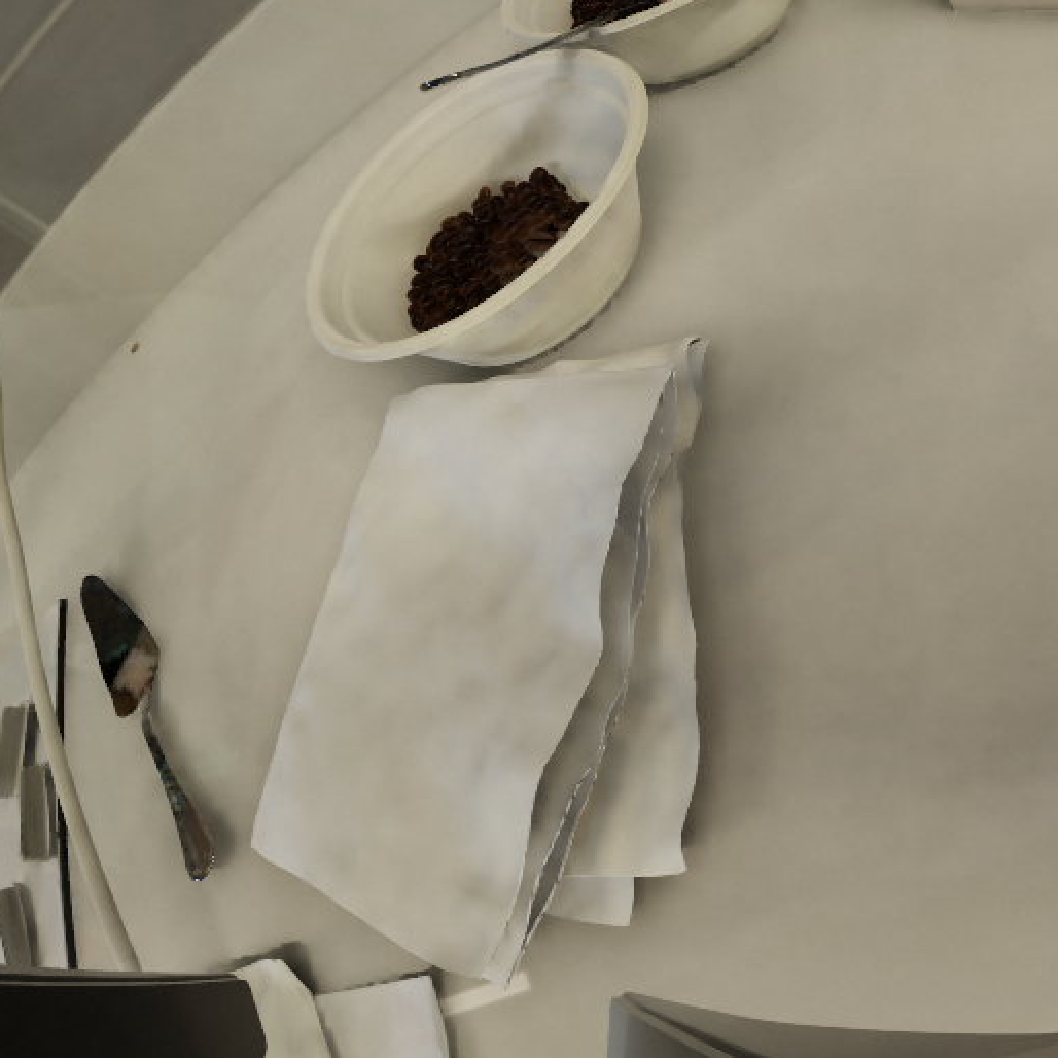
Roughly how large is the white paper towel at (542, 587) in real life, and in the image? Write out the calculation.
Real span ≈ 18.3 cm
Endpoints: (435, 965), (609, 356)
Span in the image = √((609 - 435)² + (965 - 356)²) = 633 px
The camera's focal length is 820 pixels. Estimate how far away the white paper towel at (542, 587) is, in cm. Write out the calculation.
Distance = focal length · real span / span in the image = 820 · 18.3 / 633 = 23.7 cm
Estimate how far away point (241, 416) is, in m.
0.407
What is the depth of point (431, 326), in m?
0.312
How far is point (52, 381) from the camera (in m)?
0.565
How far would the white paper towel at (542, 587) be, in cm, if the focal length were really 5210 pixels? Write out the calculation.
Distance = focal length · real span / span in the image = 5210 · 18.3 / 633 = 150.6 cm
